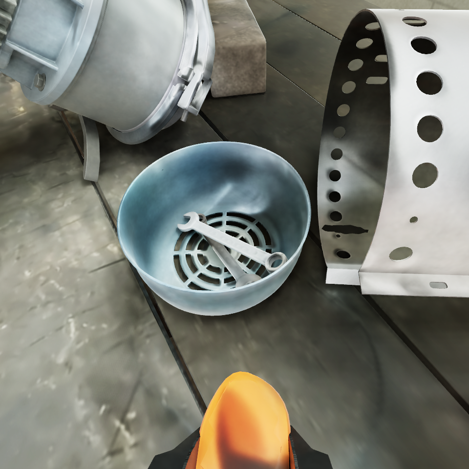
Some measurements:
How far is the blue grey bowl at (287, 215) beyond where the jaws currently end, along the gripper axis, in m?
Around 0.13 metres forward.
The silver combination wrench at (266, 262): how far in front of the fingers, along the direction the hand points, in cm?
About 7 centimetres.
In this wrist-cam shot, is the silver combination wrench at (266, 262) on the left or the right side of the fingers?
Going by the photo, right.
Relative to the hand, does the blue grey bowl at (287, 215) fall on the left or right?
From what I can see, right.
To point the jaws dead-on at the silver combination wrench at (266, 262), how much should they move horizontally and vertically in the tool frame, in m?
You'd move 0.01 metres right and 0.08 metres up.
